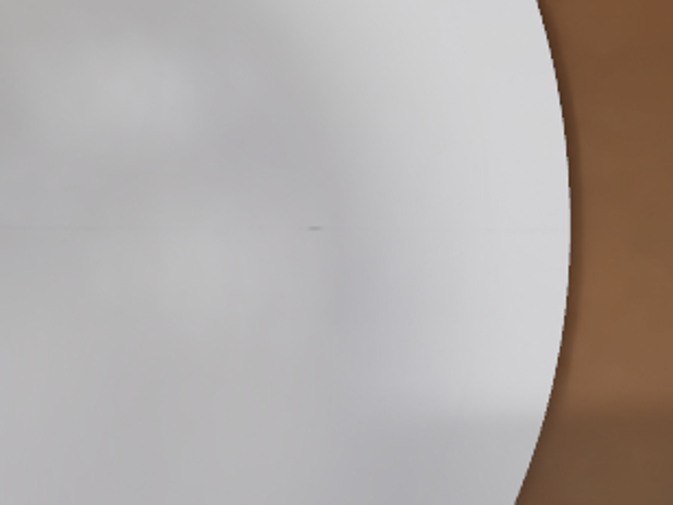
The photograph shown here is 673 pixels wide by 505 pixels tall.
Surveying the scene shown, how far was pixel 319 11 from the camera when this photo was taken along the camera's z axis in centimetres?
68.1

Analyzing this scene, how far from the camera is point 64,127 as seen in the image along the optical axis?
667mm

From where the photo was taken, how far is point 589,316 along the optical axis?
70.7 centimetres

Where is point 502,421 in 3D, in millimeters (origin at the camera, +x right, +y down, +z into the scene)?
(72, 74, 696)

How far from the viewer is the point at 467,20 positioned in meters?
0.69

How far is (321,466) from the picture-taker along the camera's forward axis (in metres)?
0.69

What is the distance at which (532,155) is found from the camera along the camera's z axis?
2.282 feet

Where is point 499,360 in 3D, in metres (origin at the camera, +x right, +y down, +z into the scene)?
(0.071, 0.047, 0.696)

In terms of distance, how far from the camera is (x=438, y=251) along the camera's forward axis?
2.266 feet

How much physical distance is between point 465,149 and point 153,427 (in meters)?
0.18

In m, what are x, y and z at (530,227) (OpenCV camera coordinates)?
(0.084, -0.011, 0.696)

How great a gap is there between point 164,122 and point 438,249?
0.13 m

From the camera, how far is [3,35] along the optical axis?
0.66 m

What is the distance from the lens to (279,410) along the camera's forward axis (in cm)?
68.2
